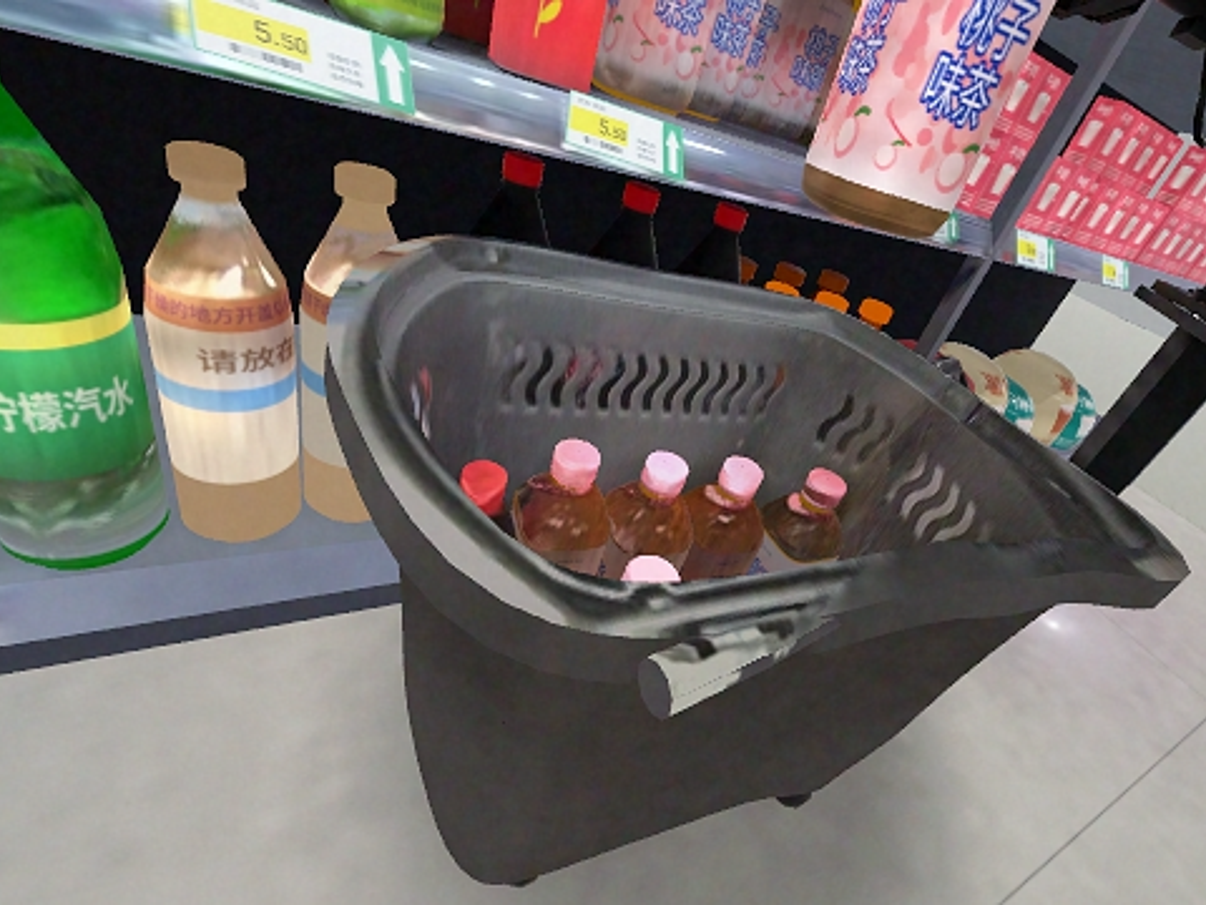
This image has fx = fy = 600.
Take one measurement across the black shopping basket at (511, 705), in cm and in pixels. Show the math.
Real size: about 45.2 cm
Edge pixels: (690, 274), (835, 778)
Size in pixels = sqrt((835 - 690)^2 + (778 - 274)^2) = 524 px
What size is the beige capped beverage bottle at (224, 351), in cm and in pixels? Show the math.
Real size: about 29.2 cm
Edge pixels: (186, 141), (258, 537)
Size in pixels = sqrt((258 - 186)^2 + (537 - 141)^2) = 402 px
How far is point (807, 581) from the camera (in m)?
0.242
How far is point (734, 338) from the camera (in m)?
0.569
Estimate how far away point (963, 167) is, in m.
0.324
